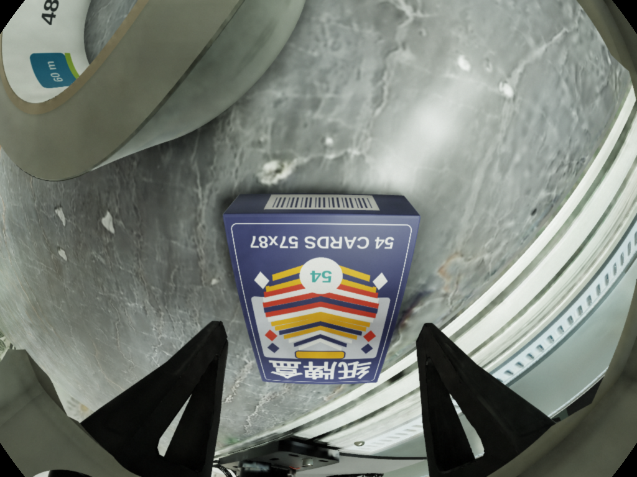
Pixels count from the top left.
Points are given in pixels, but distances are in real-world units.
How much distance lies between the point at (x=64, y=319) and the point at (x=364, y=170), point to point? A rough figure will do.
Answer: It's about 25cm.
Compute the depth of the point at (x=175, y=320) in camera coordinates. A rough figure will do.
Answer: 12cm or so.
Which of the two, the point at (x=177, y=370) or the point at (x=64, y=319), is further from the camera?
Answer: The point at (x=64, y=319) is deeper.
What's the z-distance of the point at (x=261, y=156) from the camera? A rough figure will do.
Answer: I'd estimate 8cm.
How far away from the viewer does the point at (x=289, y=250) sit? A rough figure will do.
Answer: Roughly 8cm from the viewpoint.
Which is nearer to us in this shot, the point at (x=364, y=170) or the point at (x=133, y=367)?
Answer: The point at (x=364, y=170), by the look of it.
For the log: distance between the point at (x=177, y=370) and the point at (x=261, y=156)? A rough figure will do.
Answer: Looks like 7cm.
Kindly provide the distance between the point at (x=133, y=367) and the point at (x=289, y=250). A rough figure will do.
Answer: I'd say 19cm.
